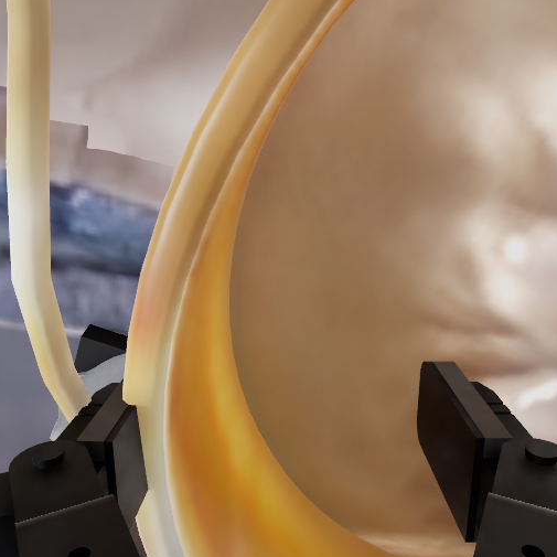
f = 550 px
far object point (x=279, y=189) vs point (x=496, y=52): Point (x=279, y=189).
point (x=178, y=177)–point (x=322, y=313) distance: 4.0 inches.
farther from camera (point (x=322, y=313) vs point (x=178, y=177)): Point (x=322, y=313).
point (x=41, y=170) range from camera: 3.3 inches.
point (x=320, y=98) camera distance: 6.3 inches.
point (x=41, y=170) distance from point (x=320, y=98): 3.8 inches.
